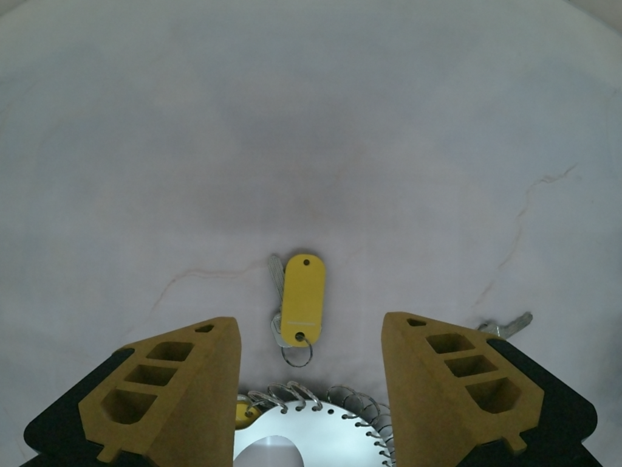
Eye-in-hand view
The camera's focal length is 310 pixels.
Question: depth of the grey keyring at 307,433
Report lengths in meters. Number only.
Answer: 0.15

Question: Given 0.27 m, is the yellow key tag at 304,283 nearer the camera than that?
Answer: yes

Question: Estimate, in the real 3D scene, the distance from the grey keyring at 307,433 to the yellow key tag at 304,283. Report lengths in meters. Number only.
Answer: 0.09

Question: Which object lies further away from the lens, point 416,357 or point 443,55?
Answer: point 443,55

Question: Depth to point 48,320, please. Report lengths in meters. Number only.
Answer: 0.16

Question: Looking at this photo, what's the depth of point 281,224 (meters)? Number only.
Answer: 0.17

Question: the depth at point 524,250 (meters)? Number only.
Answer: 0.17

